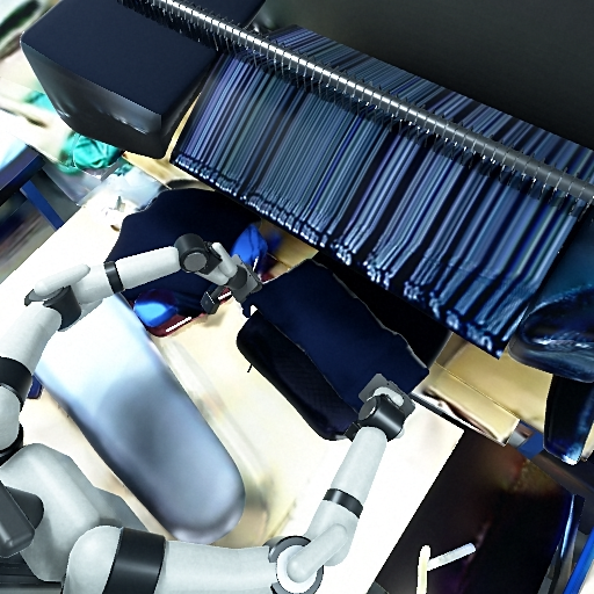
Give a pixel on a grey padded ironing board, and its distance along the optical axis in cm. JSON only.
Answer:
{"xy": [195, 502], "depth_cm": 116.6}

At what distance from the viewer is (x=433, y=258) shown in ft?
2.885

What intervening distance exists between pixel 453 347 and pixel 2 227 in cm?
171.4

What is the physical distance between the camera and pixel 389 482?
4.119 ft

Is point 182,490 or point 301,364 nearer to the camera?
point 182,490

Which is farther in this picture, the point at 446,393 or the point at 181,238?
the point at 446,393

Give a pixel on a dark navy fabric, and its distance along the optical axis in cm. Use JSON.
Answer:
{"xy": [335, 353], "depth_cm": 130.9}

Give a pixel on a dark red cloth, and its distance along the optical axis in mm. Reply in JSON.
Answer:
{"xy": [158, 331], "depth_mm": 1464}

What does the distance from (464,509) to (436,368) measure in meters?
0.373

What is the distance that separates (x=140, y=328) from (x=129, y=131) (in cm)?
47.1

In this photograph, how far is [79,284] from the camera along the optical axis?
1.090 metres

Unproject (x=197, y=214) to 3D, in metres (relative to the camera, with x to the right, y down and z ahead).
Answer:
(-0.274, -0.229, 1.566)

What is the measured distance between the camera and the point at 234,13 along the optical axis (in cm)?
111.4

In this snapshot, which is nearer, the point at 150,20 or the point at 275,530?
the point at 150,20

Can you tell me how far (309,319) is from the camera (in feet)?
4.473

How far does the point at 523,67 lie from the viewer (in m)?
1.146

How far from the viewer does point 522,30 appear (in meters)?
1.087

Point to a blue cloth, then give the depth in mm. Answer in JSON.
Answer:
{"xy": [146, 305], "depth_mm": 1454}

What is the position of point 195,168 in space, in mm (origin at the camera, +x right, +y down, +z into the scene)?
(-189, -238, 1054)

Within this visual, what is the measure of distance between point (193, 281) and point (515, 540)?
40.28 inches

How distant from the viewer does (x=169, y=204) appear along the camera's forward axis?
1.597 metres
